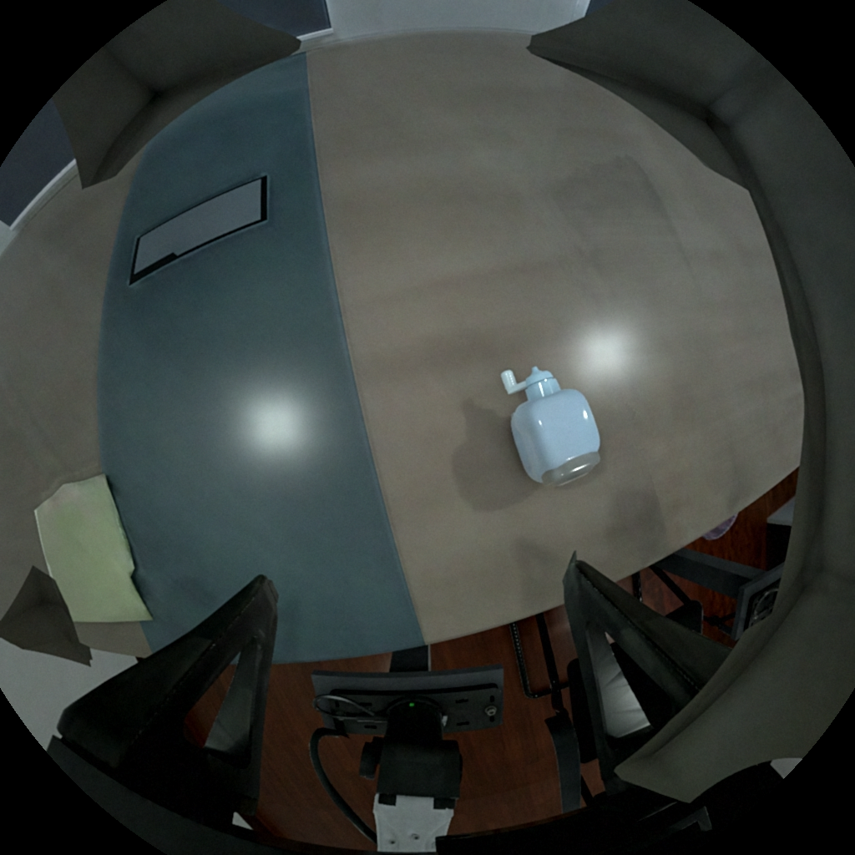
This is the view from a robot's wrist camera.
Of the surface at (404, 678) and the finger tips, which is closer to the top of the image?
The finger tips are closer to the top edge than the surface at (404, 678).
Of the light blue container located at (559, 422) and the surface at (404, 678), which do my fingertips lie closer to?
The light blue container located at (559, 422), it's closer.
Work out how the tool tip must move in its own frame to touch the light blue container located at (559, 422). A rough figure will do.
It's 0.11 meters right, 0.02 meters down and 0.16 meters forward in the gripper's frame.
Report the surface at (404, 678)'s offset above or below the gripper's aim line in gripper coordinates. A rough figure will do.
For the arm to point straight at the surface at (404, 678), its up/down shift in gripper coordinates is 0.31 meters down.
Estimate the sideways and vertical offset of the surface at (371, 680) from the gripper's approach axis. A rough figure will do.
The in-plane displacement from the gripper axis to the surface at (371, 680) amounts to 0.06 meters left and 0.31 meters down.
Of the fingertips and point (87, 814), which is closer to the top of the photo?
The fingertips are nearer the top of the photo than point (87, 814).
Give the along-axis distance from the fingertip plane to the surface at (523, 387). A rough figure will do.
Approx. 0.21 meters.
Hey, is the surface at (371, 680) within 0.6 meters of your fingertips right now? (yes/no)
Yes.
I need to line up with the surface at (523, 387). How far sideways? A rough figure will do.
For the surface at (523, 387): 0.09 meters right.
